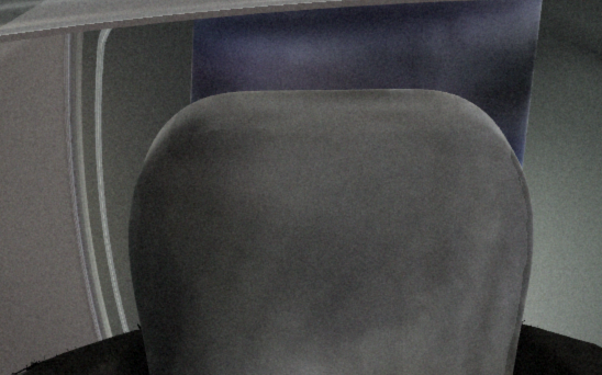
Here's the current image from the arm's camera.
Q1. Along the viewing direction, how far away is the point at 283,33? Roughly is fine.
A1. 18 centimeters

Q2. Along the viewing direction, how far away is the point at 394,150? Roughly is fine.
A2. 12 centimeters

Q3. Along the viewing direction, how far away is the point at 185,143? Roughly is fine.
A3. 12 centimeters

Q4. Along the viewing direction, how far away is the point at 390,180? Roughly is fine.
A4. 12 centimeters

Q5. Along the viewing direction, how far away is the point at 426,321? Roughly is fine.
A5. 12 centimeters

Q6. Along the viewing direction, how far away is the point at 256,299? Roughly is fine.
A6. 12 centimeters

